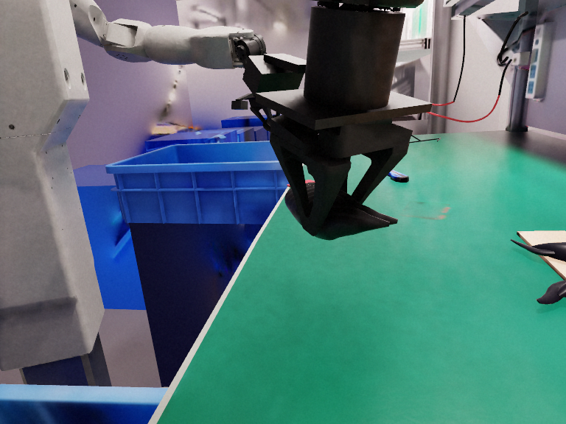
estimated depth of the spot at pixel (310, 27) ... 24 cm
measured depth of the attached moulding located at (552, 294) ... 30 cm
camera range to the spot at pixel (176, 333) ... 124 cm
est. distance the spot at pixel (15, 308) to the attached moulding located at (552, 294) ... 78 cm
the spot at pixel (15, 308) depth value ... 67 cm
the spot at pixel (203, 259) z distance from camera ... 113 cm
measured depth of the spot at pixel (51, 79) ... 59 cm
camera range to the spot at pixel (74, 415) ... 32 cm
